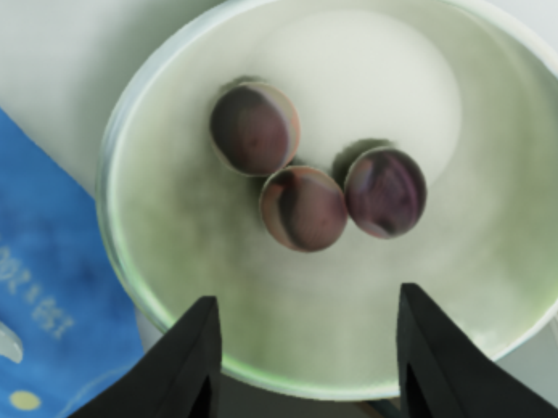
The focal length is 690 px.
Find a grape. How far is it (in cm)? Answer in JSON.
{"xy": [378, 196], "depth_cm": 19.5}
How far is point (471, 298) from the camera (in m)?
0.199
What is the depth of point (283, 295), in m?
0.214
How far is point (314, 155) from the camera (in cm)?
21.4
